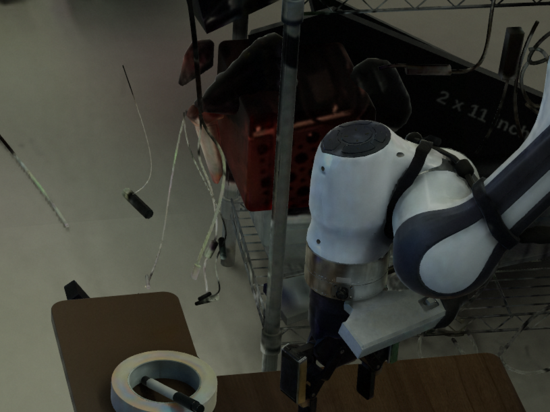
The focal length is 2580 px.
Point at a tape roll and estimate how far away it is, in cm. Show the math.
Pixel: (150, 365)
Endpoints: (111, 391), (217, 391)
Size in pixels = 217 - 111 = 106 px
True size ≈ 11.3 cm
Depth = focal length × true size / size in pixels = 2580 × 11.3 / 106 = 275.0 cm
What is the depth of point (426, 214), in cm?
255.1
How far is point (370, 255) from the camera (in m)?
2.647
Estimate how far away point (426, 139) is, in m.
2.652
